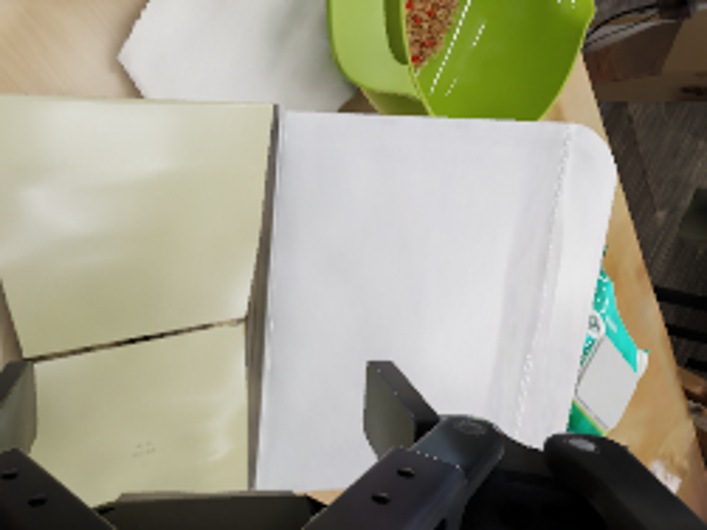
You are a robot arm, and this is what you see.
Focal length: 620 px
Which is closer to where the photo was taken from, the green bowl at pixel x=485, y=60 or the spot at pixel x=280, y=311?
the spot at pixel x=280, y=311
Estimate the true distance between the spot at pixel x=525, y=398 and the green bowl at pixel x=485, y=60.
about 300 mm
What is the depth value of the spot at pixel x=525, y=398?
about 293 mm
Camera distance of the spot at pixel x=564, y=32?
about 492 mm
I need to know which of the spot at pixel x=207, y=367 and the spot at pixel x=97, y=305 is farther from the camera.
the spot at pixel x=207, y=367
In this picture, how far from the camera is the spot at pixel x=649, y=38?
about 1920 mm
